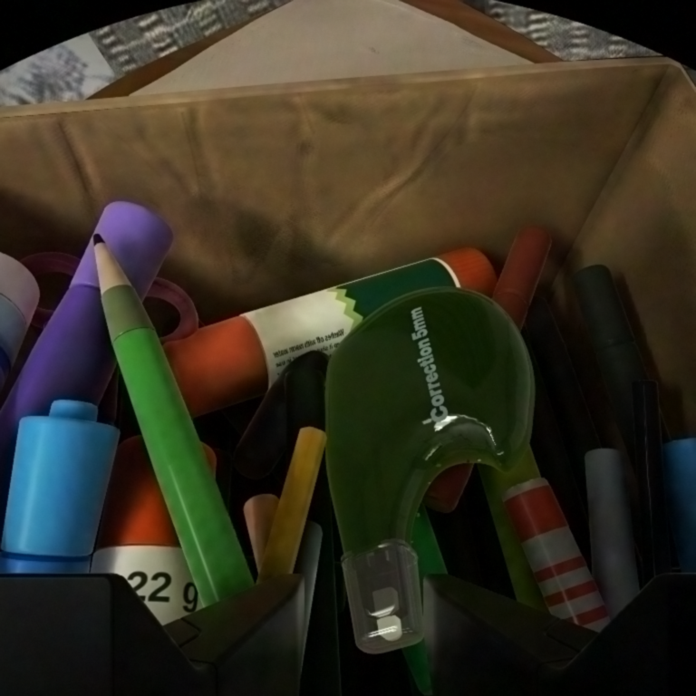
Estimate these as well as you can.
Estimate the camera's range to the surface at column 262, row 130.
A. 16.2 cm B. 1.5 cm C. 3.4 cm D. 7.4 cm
A. 16.2 cm
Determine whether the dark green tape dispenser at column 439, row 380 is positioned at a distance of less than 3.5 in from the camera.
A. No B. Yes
A. No
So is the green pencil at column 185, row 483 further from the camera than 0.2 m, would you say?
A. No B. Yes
A. No
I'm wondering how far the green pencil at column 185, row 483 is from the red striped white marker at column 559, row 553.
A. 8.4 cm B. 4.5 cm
A. 8.4 cm
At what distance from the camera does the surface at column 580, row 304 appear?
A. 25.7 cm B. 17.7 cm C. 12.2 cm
B. 17.7 cm
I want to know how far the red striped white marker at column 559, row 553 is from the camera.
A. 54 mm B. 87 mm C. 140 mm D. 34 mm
C. 140 mm
